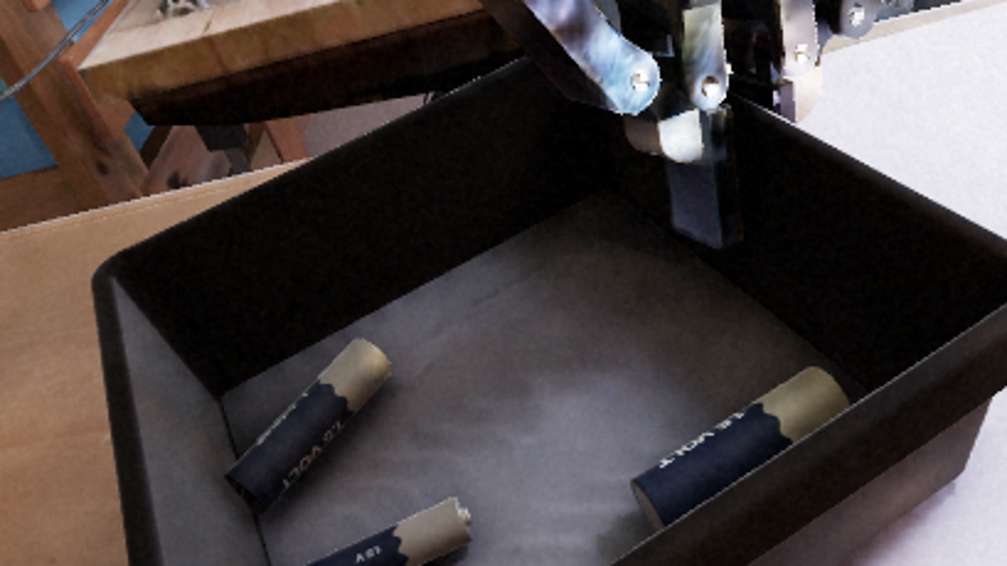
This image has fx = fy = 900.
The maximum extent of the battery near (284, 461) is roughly 5 cm.
